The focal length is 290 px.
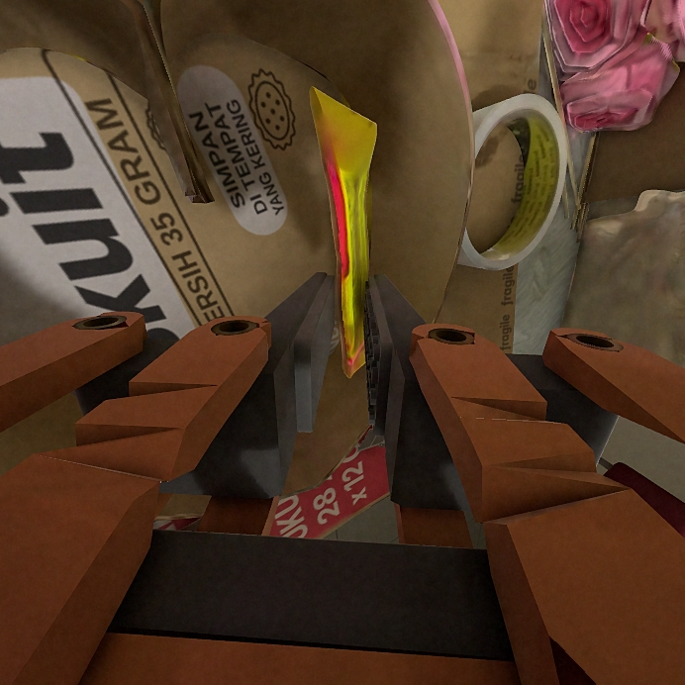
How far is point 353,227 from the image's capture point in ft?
0.306

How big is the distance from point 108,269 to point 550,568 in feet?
0.513

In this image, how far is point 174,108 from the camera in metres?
0.063

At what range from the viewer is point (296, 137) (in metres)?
0.137

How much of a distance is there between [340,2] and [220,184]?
0.077 meters

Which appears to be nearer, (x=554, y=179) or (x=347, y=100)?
(x=347, y=100)

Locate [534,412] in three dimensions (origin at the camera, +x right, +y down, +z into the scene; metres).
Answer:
(0.017, 0.006, 0.026)

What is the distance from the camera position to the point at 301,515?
0.221 metres

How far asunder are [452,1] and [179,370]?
8.83 inches

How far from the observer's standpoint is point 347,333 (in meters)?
0.108

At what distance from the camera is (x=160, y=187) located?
0.394 ft

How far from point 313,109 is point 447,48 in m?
0.044

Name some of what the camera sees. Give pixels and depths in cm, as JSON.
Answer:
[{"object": "white tape roll", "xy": [538, 185], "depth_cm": 19.7}, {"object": "yellow wrapper strip", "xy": [351, 148], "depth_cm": 8.4}]

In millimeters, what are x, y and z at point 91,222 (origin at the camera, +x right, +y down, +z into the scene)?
(-98, -48, 113)

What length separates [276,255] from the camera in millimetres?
151

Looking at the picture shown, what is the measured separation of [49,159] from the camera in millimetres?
102

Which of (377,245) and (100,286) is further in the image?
(377,245)

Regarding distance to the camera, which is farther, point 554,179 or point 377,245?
point 554,179
